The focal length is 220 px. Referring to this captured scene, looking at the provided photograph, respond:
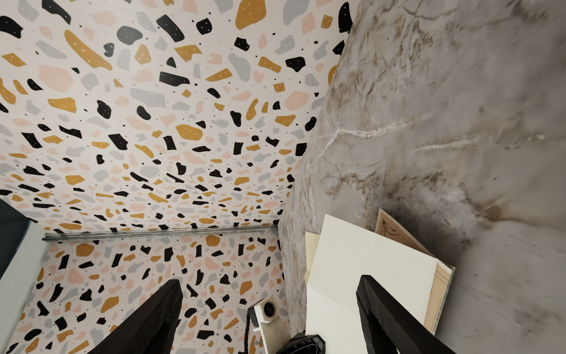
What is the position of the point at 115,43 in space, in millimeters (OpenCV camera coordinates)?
(-310, -246, 404)

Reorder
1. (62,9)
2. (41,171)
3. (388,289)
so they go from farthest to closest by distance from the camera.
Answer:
(41,171)
(62,9)
(388,289)

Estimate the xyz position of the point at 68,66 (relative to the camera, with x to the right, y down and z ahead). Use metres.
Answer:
(-0.417, -0.215, 0.425)

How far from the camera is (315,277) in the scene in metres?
0.269

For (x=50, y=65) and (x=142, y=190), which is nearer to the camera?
(x=50, y=65)

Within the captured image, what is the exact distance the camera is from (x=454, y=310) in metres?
0.209

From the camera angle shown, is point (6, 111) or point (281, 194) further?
point (281, 194)

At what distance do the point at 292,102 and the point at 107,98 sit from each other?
1.366 feet

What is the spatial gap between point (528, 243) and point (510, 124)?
88mm

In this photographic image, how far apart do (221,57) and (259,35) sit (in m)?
0.088

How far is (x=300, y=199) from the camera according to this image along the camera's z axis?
693 mm

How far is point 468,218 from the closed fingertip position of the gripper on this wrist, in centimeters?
19.9

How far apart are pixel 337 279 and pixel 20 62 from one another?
66.7 cm

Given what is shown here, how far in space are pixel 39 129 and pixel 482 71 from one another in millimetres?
825

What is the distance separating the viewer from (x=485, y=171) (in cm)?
18.3

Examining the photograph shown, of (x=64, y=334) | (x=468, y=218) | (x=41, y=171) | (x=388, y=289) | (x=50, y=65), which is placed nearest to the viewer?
(x=468, y=218)

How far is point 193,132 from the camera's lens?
585mm

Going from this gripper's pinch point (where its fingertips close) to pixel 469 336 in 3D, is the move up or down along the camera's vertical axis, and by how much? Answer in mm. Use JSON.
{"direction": "down", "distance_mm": 94}

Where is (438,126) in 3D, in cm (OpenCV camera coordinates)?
(16.0, -5.2, 22.6)

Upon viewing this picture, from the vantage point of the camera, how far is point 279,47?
441 millimetres

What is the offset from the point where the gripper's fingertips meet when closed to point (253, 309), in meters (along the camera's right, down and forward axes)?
(-0.043, 0.170, 0.265)

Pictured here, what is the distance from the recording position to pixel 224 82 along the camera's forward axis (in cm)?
48.7

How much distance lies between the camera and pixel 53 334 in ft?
2.448

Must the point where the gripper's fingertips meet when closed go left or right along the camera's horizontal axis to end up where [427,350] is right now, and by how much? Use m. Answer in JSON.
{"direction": "right", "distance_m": 0.045}

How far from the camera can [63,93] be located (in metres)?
0.464

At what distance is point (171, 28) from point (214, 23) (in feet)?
0.255

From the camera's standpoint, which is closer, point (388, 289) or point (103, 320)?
point (388, 289)
